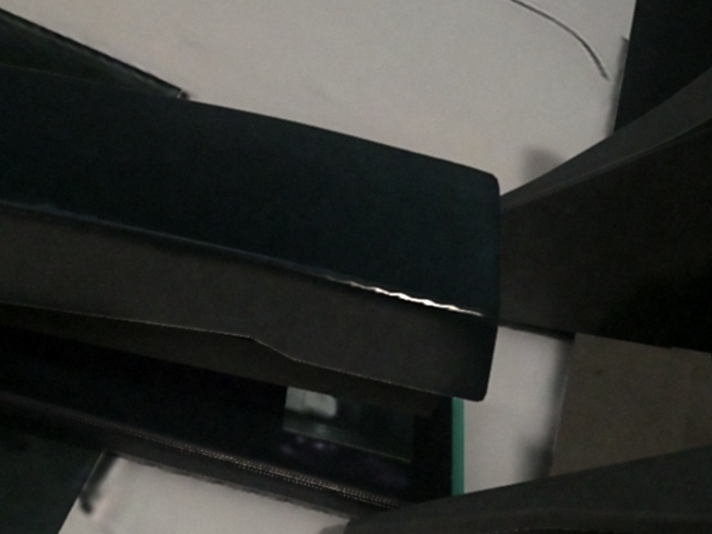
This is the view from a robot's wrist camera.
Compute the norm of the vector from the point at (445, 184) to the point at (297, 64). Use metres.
approx. 0.127 m

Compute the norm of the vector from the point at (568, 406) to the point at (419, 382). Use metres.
approx. 1.156 m

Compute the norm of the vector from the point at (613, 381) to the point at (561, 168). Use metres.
approx. 1.165 m

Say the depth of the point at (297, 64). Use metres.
approx. 0.297 m

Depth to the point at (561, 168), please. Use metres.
approx. 0.226 m

